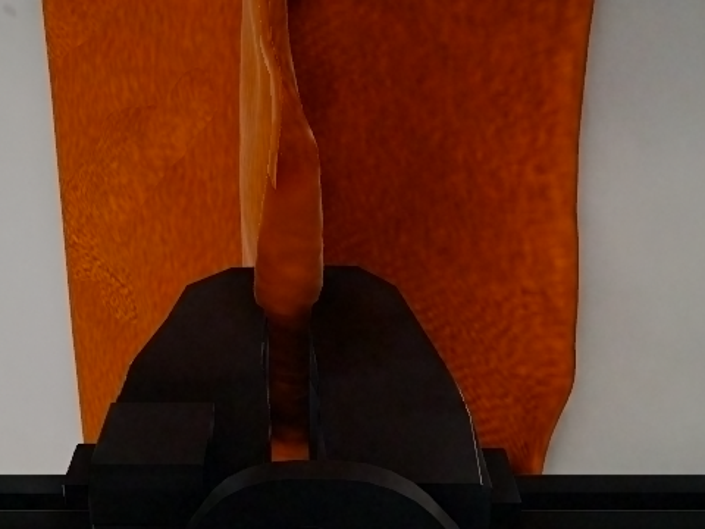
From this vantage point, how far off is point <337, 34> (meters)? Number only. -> 0.186
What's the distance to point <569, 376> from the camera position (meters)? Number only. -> 0.181
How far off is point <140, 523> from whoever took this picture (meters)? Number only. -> 0.097
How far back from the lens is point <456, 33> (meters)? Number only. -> 0.172
